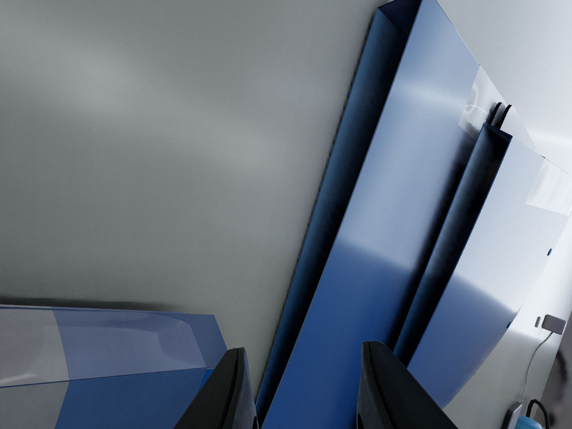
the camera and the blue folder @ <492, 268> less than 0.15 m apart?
No

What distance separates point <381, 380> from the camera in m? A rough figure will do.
About 0.08 m

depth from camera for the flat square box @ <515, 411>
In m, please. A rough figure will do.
About 1.08 m

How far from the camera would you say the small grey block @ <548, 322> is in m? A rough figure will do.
About 1.15 m

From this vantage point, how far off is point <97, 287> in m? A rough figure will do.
About 0.14 m

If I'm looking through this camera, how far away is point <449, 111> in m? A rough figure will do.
About 0.27 m

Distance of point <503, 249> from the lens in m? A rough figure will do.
About 0.36 m

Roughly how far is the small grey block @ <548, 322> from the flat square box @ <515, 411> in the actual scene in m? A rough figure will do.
About 0.21 m

